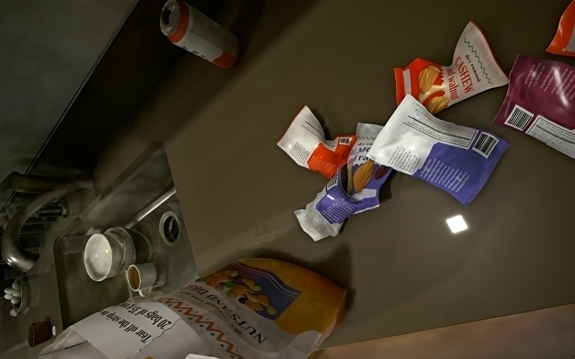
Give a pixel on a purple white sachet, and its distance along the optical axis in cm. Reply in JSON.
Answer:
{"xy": [336, 203], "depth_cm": 32.7}

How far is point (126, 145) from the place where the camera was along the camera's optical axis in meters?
0.688

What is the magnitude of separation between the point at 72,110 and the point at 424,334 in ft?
2.853

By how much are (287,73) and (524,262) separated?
370mm

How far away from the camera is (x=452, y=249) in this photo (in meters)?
0.292

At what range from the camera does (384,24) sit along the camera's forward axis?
0.341 meters

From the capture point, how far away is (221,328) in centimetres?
23.0

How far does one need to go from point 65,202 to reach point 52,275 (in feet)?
0.889

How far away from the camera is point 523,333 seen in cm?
34.1

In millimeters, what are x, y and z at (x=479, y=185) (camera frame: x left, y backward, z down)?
(-192, -271, 6)

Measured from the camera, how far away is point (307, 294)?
12.62 inches

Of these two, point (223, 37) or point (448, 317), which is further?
point (223, 37)

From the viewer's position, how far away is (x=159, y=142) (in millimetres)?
637

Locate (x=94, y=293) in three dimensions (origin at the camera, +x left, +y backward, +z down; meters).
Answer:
(0.697, -0.976, 0.410)

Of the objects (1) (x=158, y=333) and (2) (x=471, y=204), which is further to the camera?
(2) (x=471, y=204)

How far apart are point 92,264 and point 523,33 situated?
48.91 inches

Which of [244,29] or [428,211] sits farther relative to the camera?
[244,29]

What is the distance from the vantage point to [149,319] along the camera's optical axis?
22.8 centimetres
